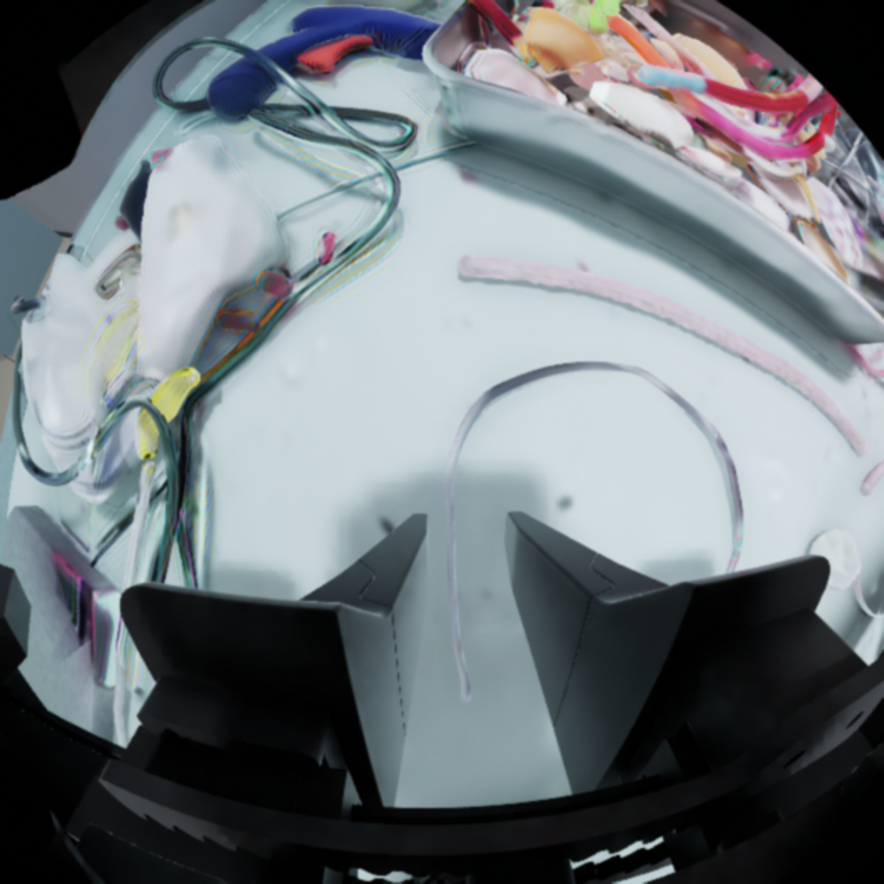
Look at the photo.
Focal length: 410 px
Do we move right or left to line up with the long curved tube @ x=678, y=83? right
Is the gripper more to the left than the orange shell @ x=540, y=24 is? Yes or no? Yes.
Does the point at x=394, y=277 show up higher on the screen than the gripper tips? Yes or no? Yes.
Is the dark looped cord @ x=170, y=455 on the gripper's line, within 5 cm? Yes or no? No.
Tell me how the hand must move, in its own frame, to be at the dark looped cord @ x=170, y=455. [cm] 9.4 left; 1.9 up; 1.0 forward
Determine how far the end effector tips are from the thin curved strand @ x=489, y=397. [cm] 4.5
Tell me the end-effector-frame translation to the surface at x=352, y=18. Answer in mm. 52 left; 234 up; 95 forward
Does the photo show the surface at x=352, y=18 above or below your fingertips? Above.
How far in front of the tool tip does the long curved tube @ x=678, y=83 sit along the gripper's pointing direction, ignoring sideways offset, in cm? 5.4
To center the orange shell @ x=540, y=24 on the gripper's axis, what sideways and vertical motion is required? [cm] 3.9 right; 20.3 up
